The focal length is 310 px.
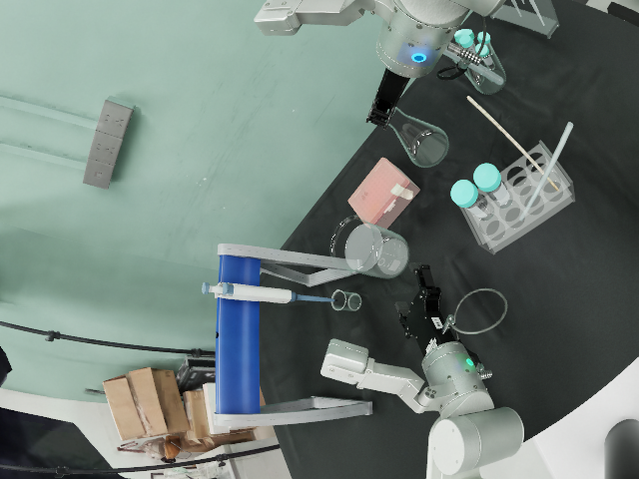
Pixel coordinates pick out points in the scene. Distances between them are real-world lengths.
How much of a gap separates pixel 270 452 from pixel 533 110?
4.692 feet

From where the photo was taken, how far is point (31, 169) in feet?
1.942

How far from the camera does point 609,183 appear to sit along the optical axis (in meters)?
0.285

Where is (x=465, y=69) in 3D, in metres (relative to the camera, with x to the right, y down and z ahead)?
(0.130, -0.151, 0.222)

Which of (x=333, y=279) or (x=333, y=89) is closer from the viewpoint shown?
(x=333, y=279)

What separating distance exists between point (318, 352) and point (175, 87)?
73.4 centimetres

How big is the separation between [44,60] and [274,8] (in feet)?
2.290

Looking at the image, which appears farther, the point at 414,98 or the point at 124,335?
the point at 124,335

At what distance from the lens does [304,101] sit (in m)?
0.835

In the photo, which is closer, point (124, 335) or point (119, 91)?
point (119, 91)

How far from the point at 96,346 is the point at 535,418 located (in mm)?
1783

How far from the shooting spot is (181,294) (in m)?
1.211

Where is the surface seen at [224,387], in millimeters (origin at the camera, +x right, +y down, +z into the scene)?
(-143, 222, 409)

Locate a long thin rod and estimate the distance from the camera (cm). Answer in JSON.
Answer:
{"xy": [542, 180], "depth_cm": 29.5}

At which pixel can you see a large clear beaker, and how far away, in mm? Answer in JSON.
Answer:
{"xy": [385, 256], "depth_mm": 476}

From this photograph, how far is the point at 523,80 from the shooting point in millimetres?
405

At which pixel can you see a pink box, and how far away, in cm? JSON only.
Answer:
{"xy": [389, 185], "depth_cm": 52.8}

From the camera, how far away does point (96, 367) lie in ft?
4.535

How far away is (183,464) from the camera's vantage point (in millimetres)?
768

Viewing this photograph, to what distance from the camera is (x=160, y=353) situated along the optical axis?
4.882ft
